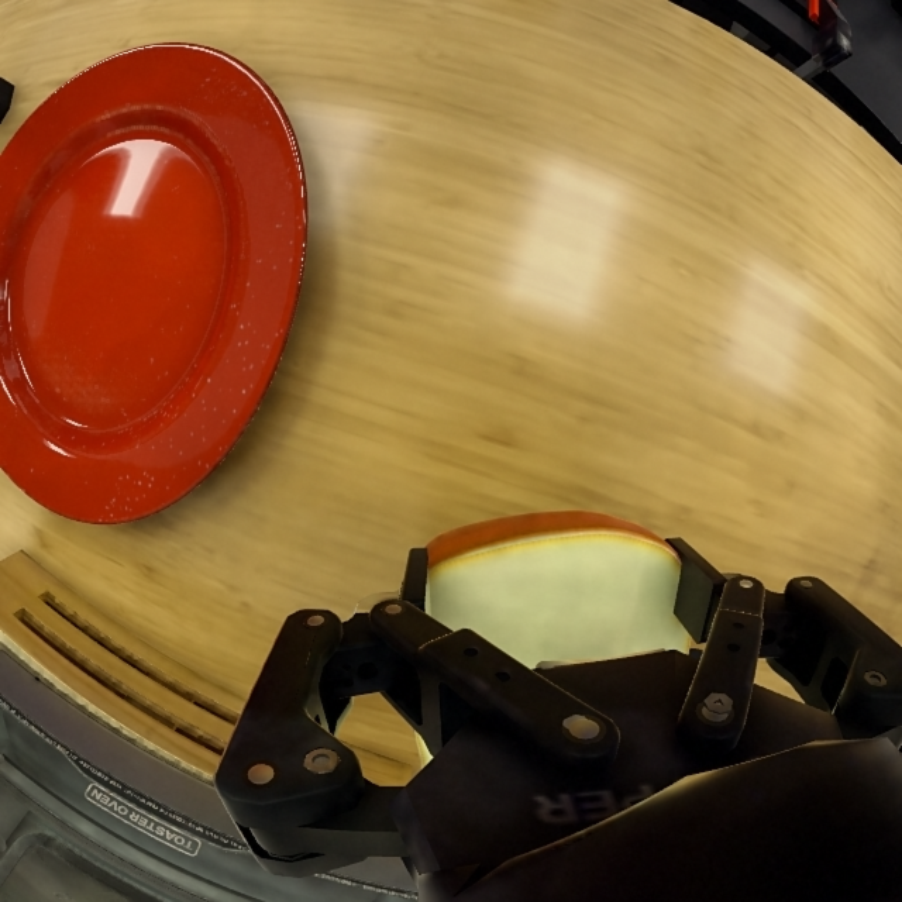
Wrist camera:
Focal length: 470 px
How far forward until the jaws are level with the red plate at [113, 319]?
47 mm.

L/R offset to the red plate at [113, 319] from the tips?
Left 209 mm.

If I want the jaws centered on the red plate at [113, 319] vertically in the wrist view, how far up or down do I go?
Up 98 mm.

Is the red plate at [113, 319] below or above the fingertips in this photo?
Above.

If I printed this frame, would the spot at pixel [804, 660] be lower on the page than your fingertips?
Yes.

